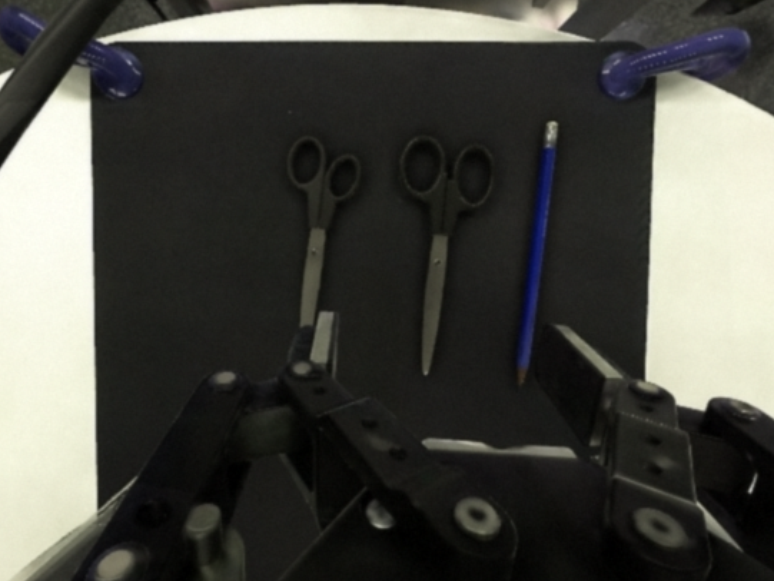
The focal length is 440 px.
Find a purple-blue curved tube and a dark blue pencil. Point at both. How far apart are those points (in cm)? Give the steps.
Purple-blue curved tube: pixel (690, 52), depth ≈ 25.8 cm
Dark blue pencil: pixel (544, 203), depth ≈ 28.2 cm
Gap in the image plane ≈ 11.4 cm
Depth gap = 28.2 − 25.8 = 2.4 cm
Distance = √(gap in the image plane² + depth gap²) = √(11.4² + 2.4²) = 11.6 cm
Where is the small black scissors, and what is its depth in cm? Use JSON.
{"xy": [325, 219], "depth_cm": 28.5}
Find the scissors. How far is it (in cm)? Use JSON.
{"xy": [442, 202], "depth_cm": 28.3}
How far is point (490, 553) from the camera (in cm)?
5.7
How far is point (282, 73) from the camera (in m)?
0.29
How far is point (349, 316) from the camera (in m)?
0.29
